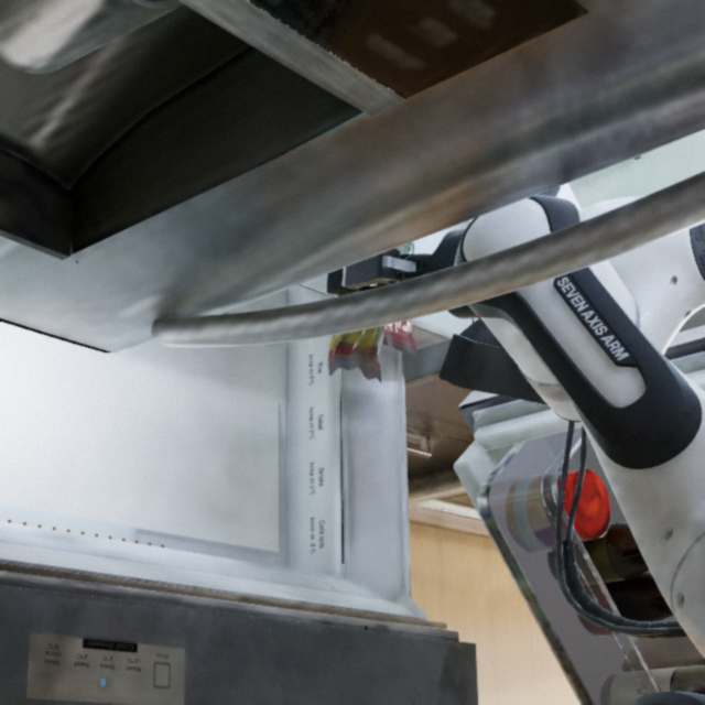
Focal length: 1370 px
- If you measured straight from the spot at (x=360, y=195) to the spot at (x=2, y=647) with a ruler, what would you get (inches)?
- 16.6 inches
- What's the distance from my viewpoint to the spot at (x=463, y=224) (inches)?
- 57.6 inches
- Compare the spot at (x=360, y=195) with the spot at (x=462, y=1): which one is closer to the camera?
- the spot at (x=462, y=1)
